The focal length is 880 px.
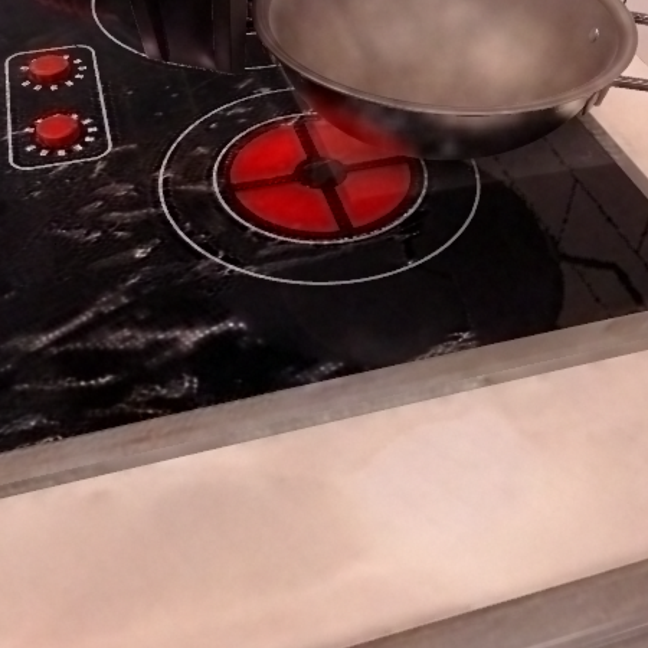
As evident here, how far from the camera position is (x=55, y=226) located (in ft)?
0.772

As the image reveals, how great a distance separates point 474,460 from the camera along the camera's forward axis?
0.190 m

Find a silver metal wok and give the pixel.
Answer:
(529, 52)

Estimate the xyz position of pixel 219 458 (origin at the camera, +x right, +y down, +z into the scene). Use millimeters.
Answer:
(-22, 29, 190)

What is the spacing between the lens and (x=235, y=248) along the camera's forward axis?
0.753 ft

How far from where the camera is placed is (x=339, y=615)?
16.6 centimetres

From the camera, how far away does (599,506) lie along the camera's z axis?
18.2 cm

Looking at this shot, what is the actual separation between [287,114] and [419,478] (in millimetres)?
134

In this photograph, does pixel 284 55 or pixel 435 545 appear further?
pixel 284 55

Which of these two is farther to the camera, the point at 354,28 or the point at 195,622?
the point at 354,28

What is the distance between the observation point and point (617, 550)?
17.5 centimetres

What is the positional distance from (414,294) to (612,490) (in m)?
0.066

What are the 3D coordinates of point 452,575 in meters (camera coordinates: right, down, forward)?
(0.025, 0.048, 0.172)

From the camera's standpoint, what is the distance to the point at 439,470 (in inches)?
7.41

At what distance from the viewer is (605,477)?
0.614ft

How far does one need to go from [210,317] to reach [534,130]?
0.292 feet

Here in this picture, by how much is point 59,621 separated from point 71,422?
0.043 meters

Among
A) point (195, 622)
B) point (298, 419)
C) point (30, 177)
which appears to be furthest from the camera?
point (30, 177)
